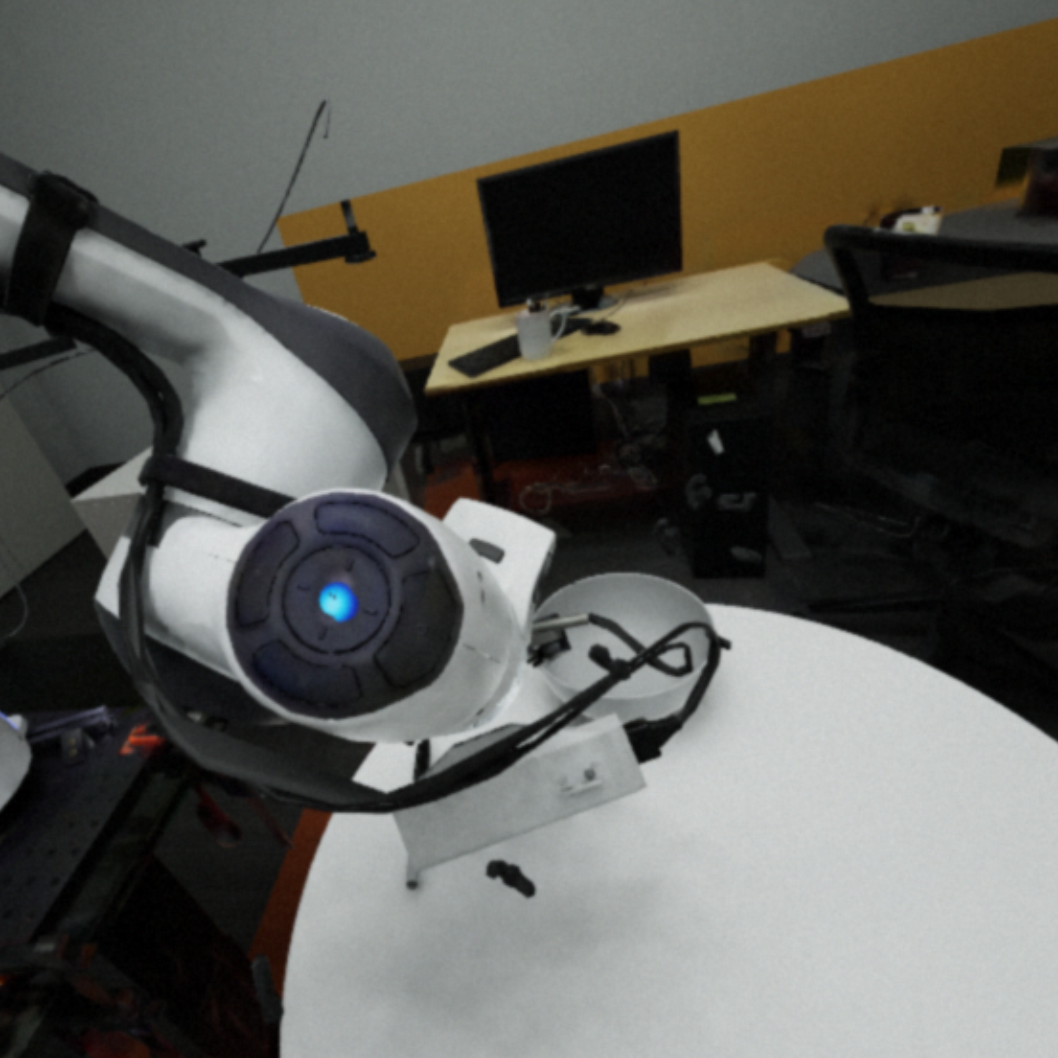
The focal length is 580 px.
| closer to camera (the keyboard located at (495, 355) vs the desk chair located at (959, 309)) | The desk chair. |
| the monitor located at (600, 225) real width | 0.6 m. |
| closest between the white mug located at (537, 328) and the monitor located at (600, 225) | The white mug. |
